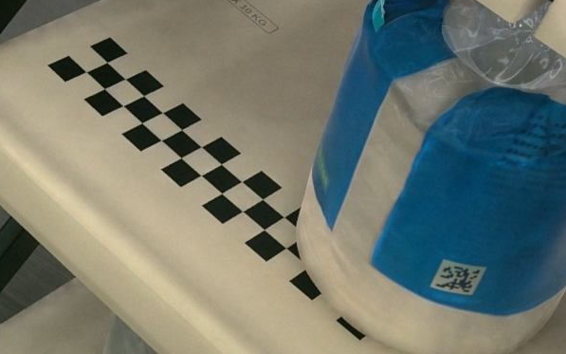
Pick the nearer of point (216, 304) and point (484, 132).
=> point (484, 132)
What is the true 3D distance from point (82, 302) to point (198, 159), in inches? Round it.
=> 9 in
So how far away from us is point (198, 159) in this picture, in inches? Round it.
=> 20 in
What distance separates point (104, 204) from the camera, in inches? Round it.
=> 18 in
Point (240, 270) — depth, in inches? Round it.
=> 18 in
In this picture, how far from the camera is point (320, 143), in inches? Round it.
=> 18 in
